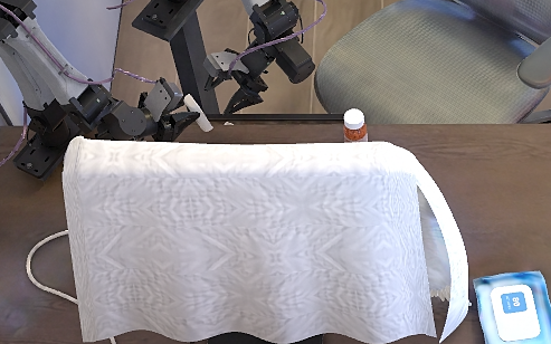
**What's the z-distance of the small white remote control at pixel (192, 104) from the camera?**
2.74 metres

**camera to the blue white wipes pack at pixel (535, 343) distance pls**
2.48 metres

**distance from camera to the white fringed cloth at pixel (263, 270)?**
2.39 metres

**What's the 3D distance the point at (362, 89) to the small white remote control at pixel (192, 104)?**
0.68 metres

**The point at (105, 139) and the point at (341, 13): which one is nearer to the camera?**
the point at (105, 139)

